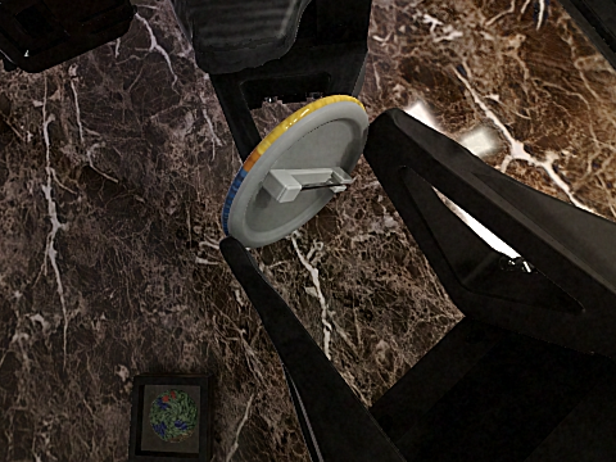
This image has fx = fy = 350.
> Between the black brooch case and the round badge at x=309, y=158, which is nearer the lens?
round badge
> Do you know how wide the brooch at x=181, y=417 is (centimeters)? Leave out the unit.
4.2
